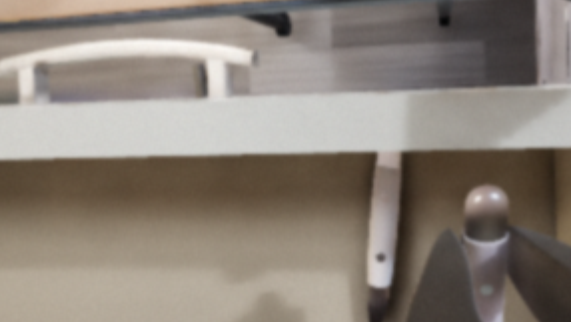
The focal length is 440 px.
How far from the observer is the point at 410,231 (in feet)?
0.81

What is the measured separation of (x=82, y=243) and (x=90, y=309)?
0.04 meters

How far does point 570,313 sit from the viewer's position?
0.327 feet

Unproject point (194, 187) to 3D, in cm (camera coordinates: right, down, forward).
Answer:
(-4.8, 1.3, 28.8)

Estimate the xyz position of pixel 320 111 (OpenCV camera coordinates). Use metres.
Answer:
(0.013, -0.017, 0.143)

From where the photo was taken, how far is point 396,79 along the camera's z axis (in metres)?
0.92

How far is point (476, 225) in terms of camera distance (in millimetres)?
130

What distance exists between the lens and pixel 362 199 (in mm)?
254

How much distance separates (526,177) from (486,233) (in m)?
0.12

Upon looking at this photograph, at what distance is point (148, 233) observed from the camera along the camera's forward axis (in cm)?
30.3

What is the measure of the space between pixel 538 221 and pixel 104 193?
25.7 cm

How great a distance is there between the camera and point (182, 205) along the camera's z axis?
0.29m

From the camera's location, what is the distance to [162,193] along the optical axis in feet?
0.97

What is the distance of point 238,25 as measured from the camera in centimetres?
102.1

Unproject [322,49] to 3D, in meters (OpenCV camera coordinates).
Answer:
(0.090, -0.251, 0.963)
